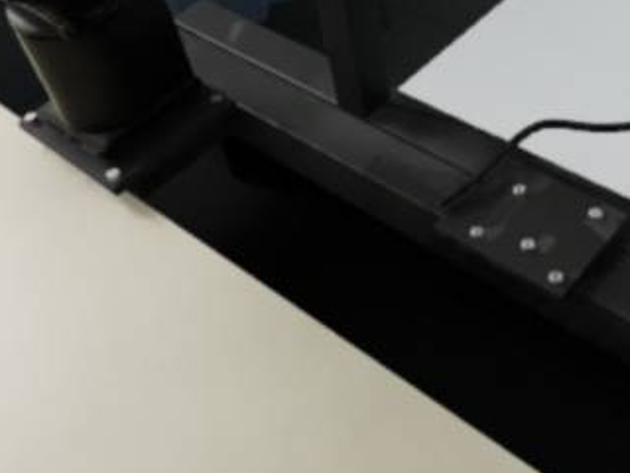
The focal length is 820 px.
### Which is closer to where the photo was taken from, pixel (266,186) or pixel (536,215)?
pixel (536,215)

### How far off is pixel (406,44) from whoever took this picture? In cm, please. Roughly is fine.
189 cm

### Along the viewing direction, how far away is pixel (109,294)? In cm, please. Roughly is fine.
54 cm

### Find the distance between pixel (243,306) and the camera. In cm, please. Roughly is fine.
51 cm

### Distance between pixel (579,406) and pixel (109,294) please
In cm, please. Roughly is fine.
32 cm

